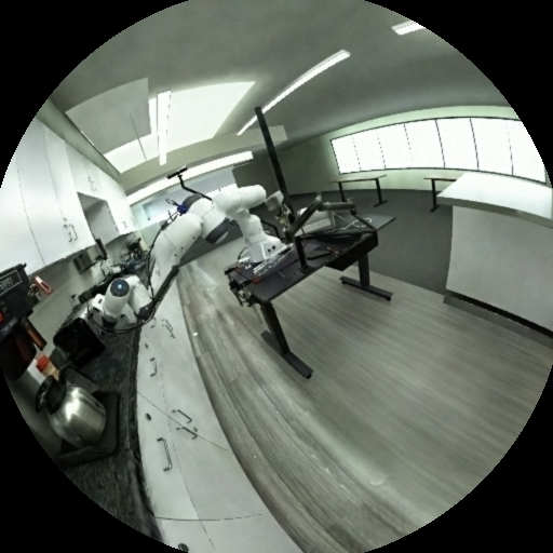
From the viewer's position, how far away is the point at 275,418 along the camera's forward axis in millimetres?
1021

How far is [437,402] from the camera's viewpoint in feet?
2.348

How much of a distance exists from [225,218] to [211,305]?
6.611 ft

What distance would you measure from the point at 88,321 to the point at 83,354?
156 mm

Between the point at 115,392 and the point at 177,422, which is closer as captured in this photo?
the point at 115,392

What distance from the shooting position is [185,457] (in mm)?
404

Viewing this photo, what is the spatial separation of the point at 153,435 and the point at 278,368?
1.101 metres

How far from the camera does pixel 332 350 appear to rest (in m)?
1.374

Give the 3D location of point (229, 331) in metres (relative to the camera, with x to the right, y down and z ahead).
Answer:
(-0.476, 0.552, 1.936)

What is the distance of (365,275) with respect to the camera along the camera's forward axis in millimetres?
1697

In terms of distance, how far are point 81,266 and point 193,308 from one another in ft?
5.343

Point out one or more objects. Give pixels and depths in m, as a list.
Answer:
- cabinet door [193,454]: 0.462 m
- kitchen drawer [156,467]: 0.261 m

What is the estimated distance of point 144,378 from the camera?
0.541 meters

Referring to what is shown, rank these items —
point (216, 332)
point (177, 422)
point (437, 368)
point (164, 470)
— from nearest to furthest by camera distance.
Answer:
point (164, 470) → point (177, 422) → point (437, 368) → point (216, 332)

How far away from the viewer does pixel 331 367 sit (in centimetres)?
124.5

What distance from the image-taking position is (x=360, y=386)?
1.045m

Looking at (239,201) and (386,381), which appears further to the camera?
(386,381)

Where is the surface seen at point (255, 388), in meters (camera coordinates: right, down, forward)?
(-0.150, 0.797, 1.268)
